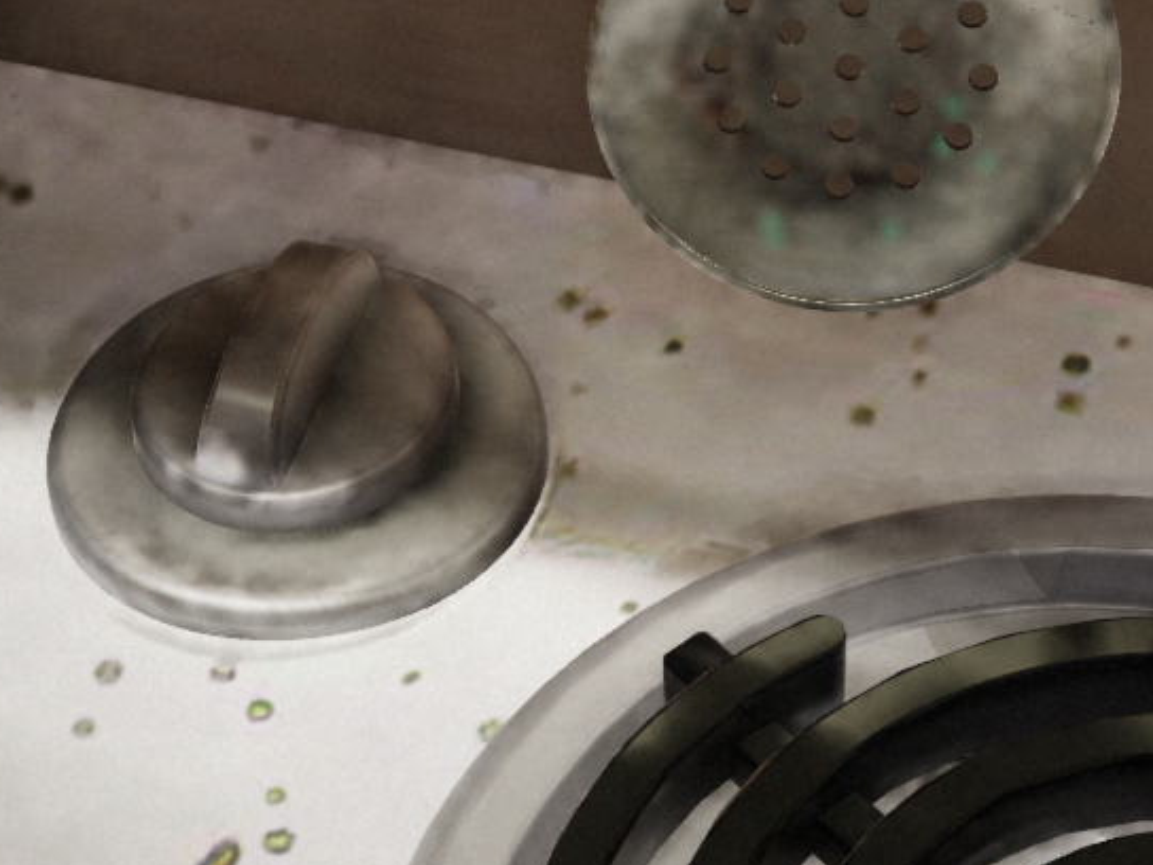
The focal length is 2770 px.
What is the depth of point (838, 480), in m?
0.29
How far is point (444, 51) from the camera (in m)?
0.32
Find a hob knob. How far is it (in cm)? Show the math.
Pixel: (242, 410)
Edge pixels: (151, 481), (438, 315)
Span in pixels = sqrt((438 - 151)**2 + (481 - 315)**2) = 332 px
Actual span ~ 3.6 cm
Distance = focal length * actual span / span in pixels = 2770 * 3.6 / 332 = 30.0 cm
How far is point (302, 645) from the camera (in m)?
0.28
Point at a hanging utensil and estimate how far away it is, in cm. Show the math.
Pixel: (800, 257)
Edge pixels: (587, 77), (1120, 77)
Span in pixels = 1120 - 587 = 533 px
Actual span ~ 4.2 cm
Distance = focal length * actual span / span in pixels = 2770 * 4.2 / 533 = 21.8 cm
